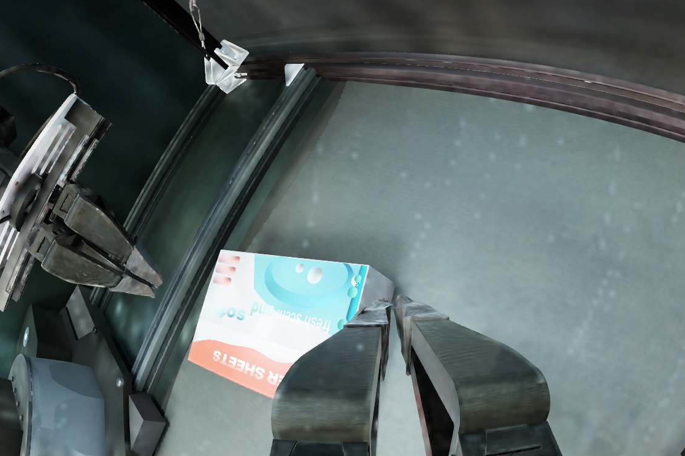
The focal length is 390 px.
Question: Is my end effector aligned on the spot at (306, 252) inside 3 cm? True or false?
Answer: false

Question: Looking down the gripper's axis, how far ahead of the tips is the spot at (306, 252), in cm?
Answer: around 11.2 cm

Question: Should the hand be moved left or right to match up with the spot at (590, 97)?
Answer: right

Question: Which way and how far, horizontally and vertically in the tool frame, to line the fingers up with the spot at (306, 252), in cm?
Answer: left 5.0 cm / down 3.6 cm

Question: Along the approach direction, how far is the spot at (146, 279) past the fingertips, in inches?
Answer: around 2.9 in

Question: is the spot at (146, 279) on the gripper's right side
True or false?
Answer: false

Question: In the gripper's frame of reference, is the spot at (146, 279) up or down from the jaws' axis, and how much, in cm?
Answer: down 3.6 cm

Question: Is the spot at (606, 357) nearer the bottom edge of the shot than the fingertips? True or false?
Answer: true

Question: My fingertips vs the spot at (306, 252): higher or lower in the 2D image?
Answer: lower

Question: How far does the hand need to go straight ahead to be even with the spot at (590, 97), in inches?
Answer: around 3.2 in

